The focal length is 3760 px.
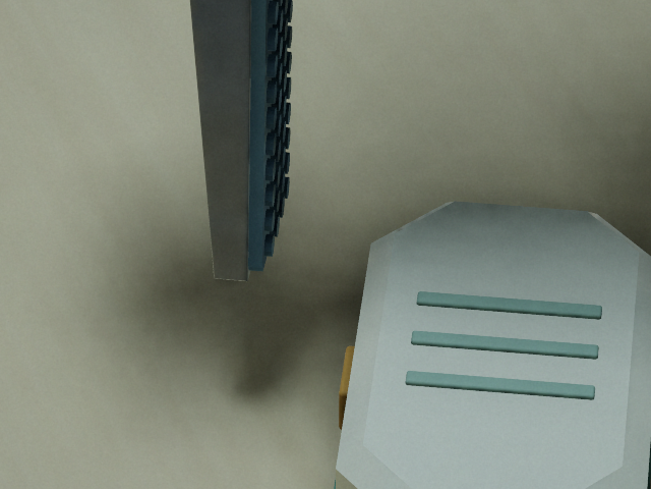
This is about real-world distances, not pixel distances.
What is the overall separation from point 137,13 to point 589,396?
132mm

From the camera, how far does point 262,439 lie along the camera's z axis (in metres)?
0.537

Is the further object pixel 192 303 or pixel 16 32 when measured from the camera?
pixel 16 32

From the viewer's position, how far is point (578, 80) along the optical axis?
59.7 cm

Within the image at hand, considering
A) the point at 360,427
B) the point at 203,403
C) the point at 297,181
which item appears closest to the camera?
the point at 360,427

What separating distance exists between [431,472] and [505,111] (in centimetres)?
10.5

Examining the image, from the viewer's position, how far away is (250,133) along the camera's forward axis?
514 millimetres

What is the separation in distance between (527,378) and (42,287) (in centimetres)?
8.5

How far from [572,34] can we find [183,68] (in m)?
0.063

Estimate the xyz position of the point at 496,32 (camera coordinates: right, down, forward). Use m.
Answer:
(0.028, -0.034, 0.606)

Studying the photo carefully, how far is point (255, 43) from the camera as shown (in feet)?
1.662

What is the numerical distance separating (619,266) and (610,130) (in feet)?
0.199

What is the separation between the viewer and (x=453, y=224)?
537 millimetres

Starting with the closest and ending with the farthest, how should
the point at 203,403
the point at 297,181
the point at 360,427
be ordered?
the point at 360,427
the point at 203,403
the point at 297,181

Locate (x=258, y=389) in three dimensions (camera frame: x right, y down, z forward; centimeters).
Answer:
(-1.0, 2.1, 54.5)

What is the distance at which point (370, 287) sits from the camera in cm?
53.1

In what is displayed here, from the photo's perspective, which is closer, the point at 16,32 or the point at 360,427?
the point at 360,427

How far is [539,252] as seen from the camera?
533 millimetres

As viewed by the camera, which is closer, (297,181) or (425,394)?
(425,394)

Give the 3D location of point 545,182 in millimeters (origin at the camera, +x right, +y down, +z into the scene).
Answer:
(34, -9, 579)

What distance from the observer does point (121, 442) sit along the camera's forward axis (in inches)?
21.14

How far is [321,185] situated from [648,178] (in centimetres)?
5.0

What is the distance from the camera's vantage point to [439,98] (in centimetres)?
59.4
